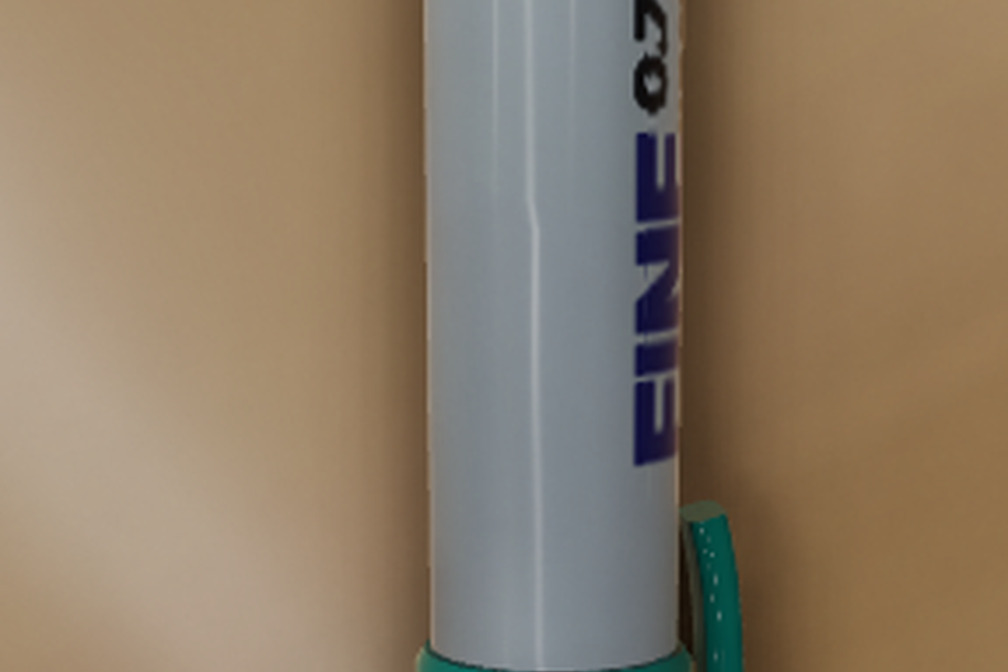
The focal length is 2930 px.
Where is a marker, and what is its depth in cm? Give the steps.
Location: (586, 516)
Endpoints: (427, 215), (681, 215)
Apparent size = 681 - 427 = 254 px
Actual size ~ 1.0 cm
Distance = focal length * actual size / apparent size = 2930 * 1.0 / 254 = 11.5 cm
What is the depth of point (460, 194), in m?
0.12
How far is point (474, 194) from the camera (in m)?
0.12
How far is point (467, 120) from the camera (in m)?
0.12
